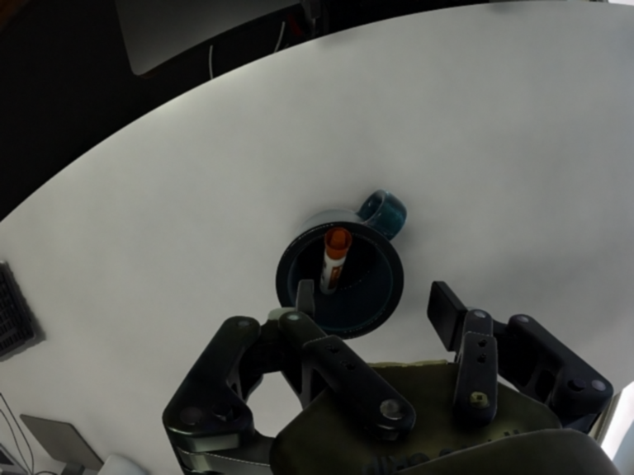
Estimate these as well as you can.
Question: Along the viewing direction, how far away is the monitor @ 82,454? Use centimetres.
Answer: About 47.0 cm

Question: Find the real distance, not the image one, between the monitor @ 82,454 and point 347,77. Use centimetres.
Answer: About 89.9 cm

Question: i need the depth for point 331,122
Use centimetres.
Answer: About 30.3 cm

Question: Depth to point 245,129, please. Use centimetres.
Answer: About 30.6 cm

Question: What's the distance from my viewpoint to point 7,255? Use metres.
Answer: About 0.352 m

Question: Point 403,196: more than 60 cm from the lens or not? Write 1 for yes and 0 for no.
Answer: 0

